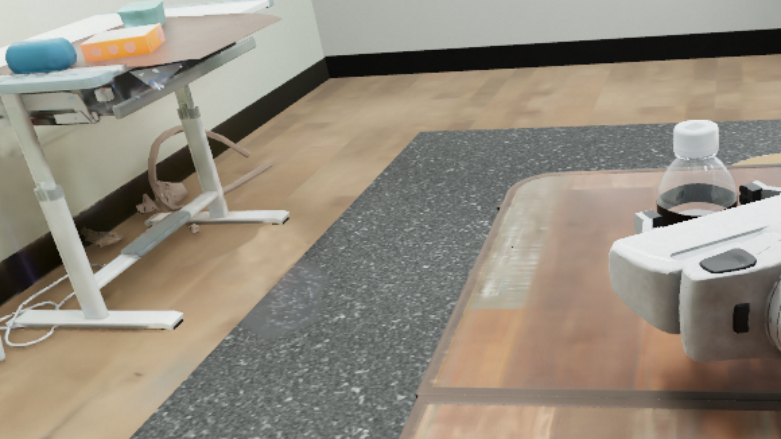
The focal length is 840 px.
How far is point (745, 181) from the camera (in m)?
0.920
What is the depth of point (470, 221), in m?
2.590
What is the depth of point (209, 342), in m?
2.146
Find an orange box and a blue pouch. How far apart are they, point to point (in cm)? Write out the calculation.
Orange box: pixel (123, 41), depth: about 191.9 cm
Blue pouch: pixel (43, 57), depth: about 186.0 cm
Gap across the image: about 15.7 cm
Depth gap = 191.9 - 186.0 = 5.9 cm
Straight-line distance = sqrt(gap across the image^2 + depth gap^2) = sqrt(15.7^2 + 5.9^2) = 16.8 cm
